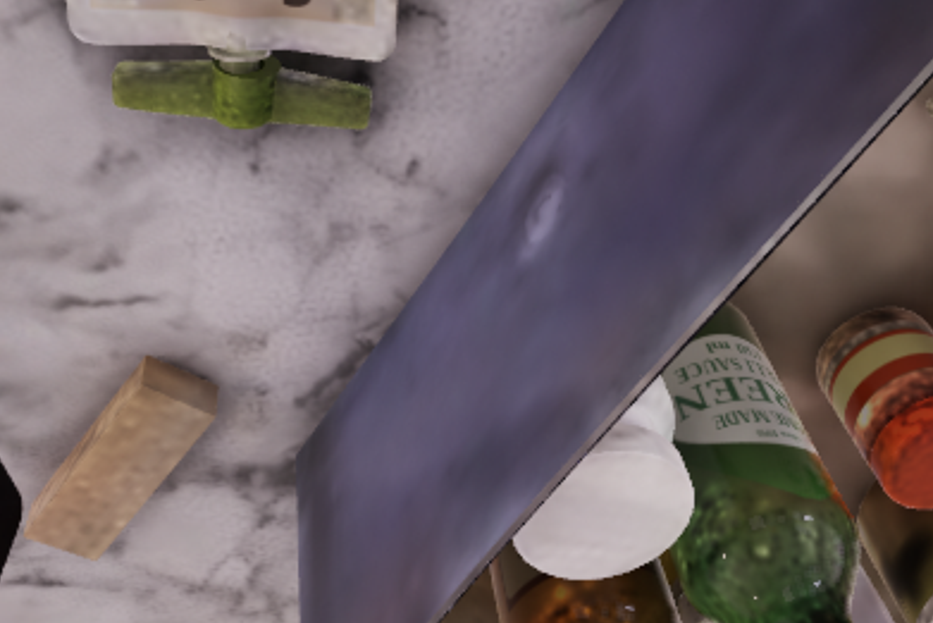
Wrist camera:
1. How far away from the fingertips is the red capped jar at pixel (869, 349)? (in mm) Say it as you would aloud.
Two hundred seventy-seven millimetres
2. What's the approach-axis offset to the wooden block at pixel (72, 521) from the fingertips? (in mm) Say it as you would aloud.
One hundred thirteen millimetres
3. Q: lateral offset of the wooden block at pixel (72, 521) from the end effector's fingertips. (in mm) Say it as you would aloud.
Left one hundred forty millimetres
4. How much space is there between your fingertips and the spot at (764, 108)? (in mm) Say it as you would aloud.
One hundred twenty-eight millimetres
